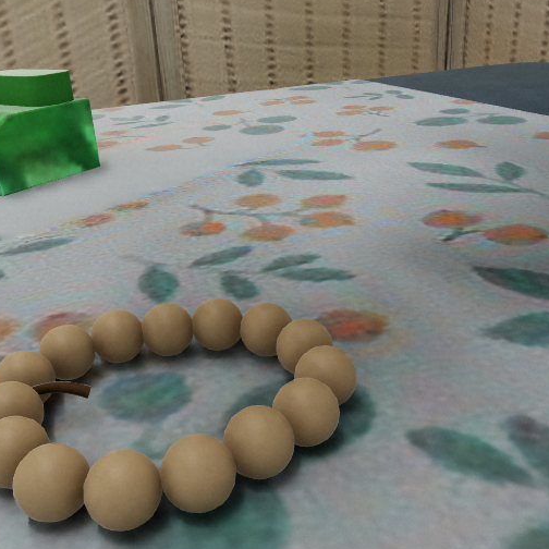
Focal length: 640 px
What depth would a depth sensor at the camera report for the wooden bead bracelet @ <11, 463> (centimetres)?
12.2
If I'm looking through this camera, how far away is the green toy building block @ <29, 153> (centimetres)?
34.4
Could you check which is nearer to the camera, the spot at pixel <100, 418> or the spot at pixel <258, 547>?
spot at pixel <258, 547>
